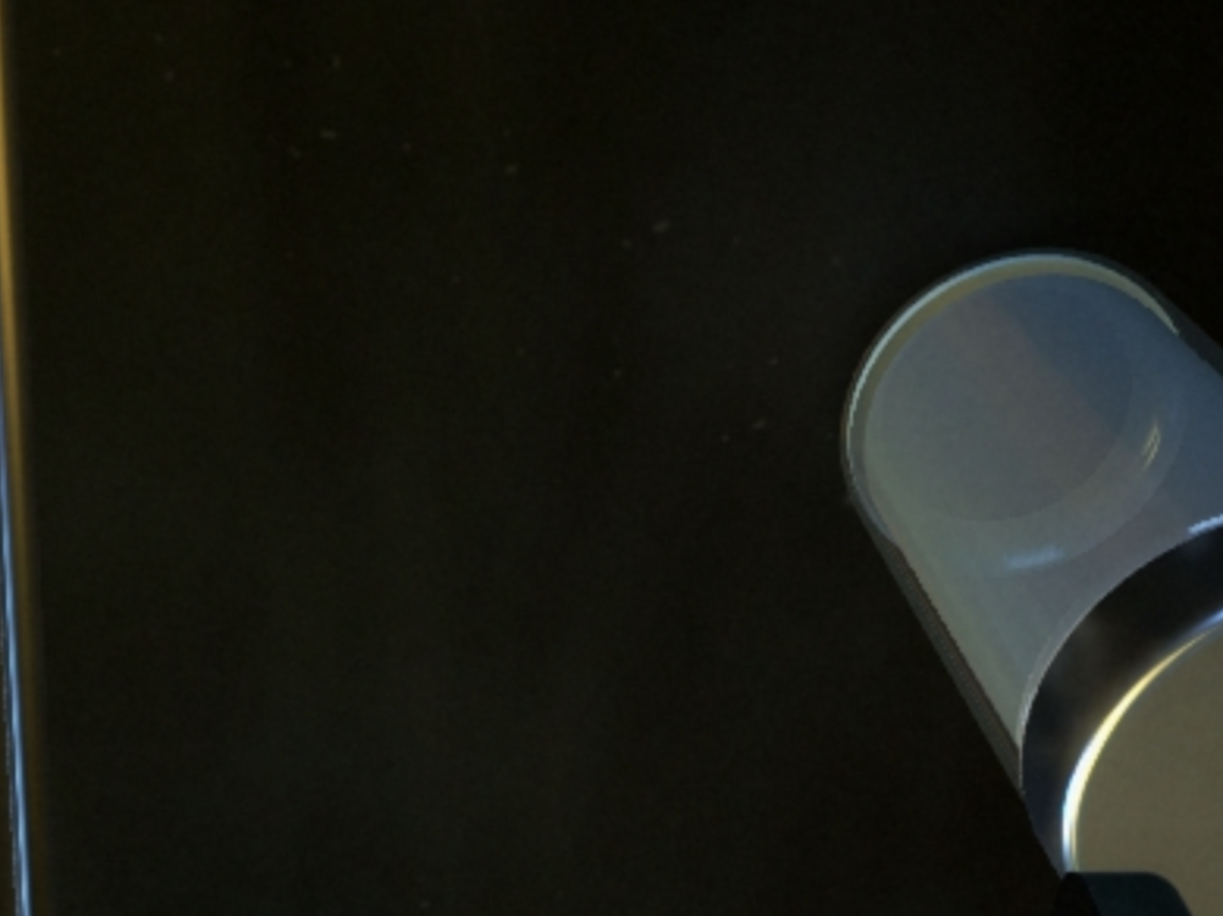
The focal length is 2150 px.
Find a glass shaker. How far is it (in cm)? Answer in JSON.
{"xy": [973, 500], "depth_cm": 21.8}
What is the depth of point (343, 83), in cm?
24.2
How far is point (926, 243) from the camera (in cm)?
25.5
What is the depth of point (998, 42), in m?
0.243
